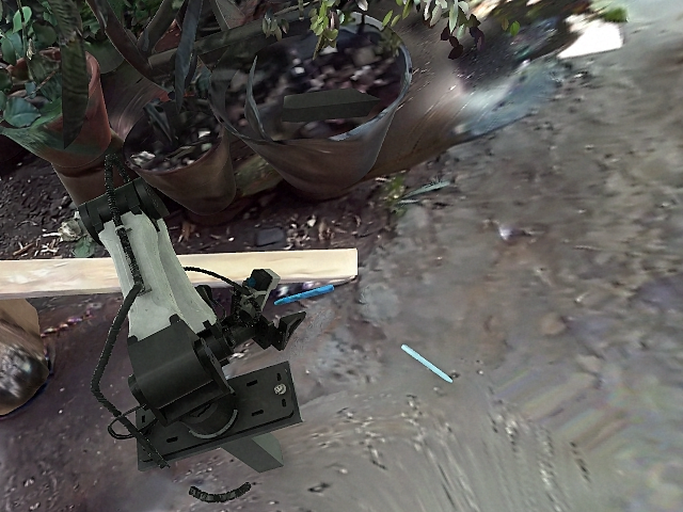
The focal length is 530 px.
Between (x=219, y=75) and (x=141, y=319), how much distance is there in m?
0.659

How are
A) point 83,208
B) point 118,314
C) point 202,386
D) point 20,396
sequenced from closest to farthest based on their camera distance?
point 118,314 → point 202,386 → point 83,208 → point 20,396

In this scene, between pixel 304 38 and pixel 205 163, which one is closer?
pixel 205 163

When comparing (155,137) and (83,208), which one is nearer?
(83,208)

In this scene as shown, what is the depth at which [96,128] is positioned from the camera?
989 millimetres

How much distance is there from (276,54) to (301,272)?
1.597 ft

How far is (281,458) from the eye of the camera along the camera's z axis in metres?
0.877

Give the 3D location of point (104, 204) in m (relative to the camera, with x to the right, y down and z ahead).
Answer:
(-0.316, -0.069, 0.699)

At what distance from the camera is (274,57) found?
3.726ft

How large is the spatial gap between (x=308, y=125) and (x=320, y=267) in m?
0.275

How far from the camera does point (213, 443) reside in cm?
65.0

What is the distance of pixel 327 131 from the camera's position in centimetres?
99.1

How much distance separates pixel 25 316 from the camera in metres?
1.041

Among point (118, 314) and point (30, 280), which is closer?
point (118, 314)

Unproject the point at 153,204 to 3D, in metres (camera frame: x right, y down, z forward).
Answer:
(-0.255, -0.070, 0.711)

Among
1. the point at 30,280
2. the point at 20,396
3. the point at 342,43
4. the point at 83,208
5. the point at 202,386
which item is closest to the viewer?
the point at 202,386

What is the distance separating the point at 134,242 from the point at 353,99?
1.679 ft

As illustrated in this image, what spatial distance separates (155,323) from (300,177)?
569 mm

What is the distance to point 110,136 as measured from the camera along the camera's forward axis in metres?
1.062

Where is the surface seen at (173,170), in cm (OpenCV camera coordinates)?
(-31.3, -16.0, 97.9)

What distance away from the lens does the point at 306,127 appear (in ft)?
3.300

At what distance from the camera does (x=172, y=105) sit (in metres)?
1.093

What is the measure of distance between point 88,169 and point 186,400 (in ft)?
2.111
